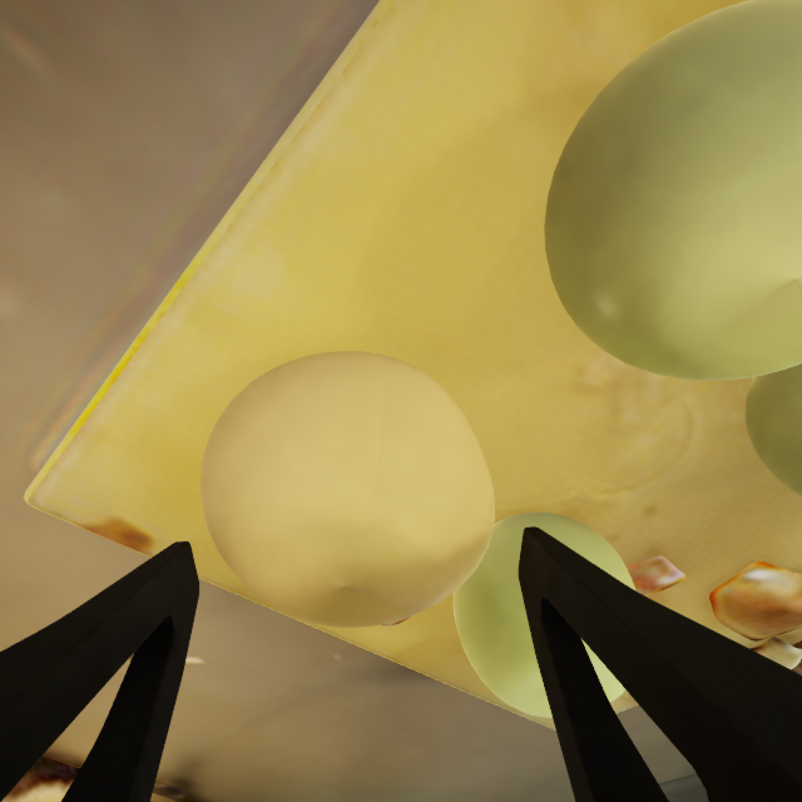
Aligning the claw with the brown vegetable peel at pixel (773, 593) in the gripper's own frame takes 15.4 centimeters to the right and 7.2 centimeters down.
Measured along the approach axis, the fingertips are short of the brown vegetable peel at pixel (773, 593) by 4.8 centimeters.
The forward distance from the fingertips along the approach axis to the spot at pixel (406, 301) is 3.5 centimeters.
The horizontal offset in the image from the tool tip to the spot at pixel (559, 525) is 5.9 centimeters to the right.
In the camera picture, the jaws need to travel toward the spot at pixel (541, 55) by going up.
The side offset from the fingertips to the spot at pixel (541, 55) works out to 3.6 centimeters to the right.
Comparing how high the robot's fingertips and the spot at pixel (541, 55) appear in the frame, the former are lower.
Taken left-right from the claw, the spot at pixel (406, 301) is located 1.2 centimeters to the right.
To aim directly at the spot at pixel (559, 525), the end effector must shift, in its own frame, down.
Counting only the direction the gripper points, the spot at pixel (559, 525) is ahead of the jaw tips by 3.4 centimeters.
